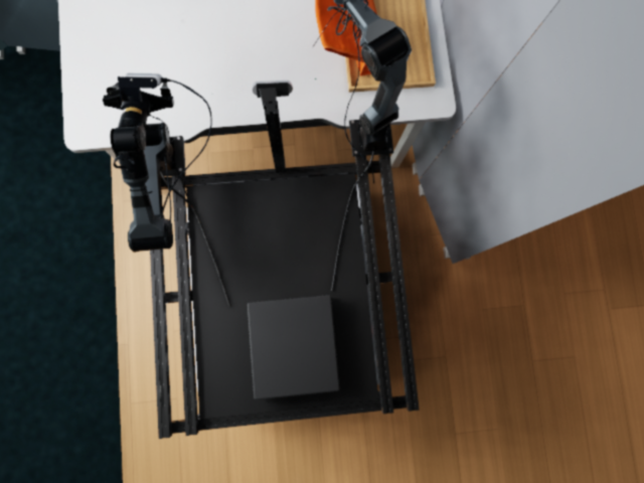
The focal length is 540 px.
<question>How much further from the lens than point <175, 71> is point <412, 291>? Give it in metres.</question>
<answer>approx. 0.67 m</answer>
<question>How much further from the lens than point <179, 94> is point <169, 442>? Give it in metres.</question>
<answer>approx. 0.56 m</answer>
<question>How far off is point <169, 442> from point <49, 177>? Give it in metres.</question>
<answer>approx. 1.23 m</answer>
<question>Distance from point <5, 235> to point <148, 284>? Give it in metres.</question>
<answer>approx. 0.63 m</answer>
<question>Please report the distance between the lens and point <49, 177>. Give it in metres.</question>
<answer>approx. 2.37 m</answer>
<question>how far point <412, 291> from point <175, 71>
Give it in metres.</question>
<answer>approx. 1.30 m</answer>
